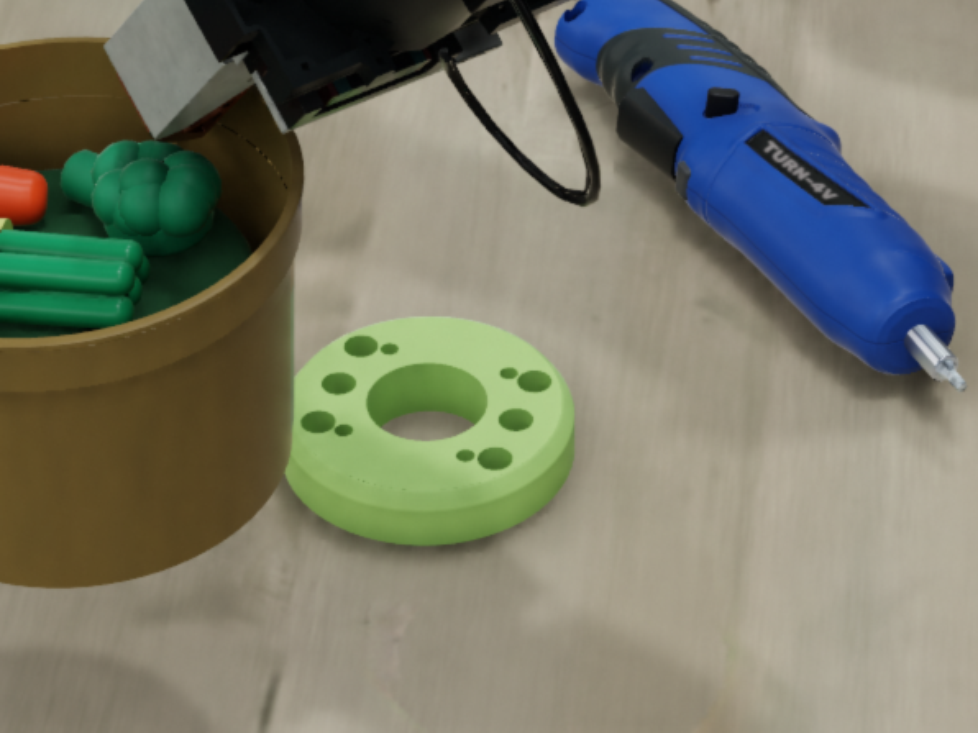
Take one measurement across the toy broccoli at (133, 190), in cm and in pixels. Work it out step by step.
Physical size ≈ 4.5 cm
Endpoints: (64, 166), (213, 219)
Size in pixels = √((213 - 64)² + (219 - 166)²) = 158 px
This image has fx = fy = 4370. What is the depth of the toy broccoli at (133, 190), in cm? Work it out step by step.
Distance from the camera = focal length × physical size / size in pixels = 4370 × 4.5 / 158 = 124.5 cm
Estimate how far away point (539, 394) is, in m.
1.347
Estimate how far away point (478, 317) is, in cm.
140.8
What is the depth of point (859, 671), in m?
1.279
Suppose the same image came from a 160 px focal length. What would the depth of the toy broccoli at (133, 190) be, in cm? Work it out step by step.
Distance from the camera = focal length × physical size / size in pixels = 160 × 4.5 / 158 = 4.6 cm
